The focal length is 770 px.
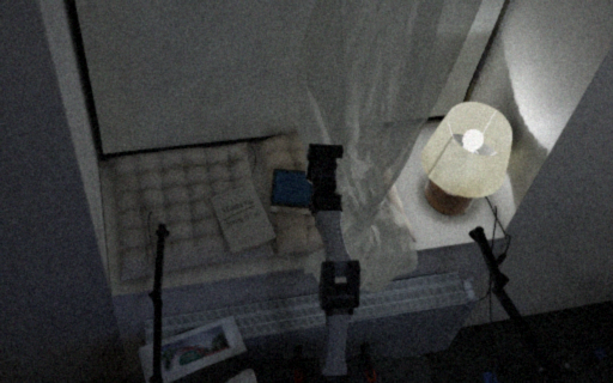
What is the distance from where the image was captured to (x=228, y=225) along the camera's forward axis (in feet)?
7.526

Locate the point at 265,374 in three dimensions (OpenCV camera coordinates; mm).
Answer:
(-114, 502, 2127)

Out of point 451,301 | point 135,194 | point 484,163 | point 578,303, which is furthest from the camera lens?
point 578,303

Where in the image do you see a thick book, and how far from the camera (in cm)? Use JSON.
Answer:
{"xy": [244, 202], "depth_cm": 233.7}

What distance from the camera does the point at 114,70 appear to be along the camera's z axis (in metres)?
2.124

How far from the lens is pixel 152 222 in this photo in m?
2.305

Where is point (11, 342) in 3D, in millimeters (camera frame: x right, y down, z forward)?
(-903, 463, 2367)

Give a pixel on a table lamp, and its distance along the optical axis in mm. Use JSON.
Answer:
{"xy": [451, 183], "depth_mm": 2294}

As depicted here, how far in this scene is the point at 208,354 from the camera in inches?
93.02

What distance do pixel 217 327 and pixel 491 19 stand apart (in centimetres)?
124.7

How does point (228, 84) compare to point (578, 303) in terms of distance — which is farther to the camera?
point (578, 303)

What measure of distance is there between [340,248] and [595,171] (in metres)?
0.892

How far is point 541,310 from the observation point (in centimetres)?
314.2

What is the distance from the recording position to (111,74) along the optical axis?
213.7 cm

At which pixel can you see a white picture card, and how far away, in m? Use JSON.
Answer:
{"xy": [205, 352], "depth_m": 2.364}

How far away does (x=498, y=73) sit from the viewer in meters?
2.371

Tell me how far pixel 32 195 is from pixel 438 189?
48.32 inches

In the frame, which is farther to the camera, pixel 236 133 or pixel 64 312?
pixel 236 133

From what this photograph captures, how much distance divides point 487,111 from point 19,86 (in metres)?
1.384

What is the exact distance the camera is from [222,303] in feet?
8.002
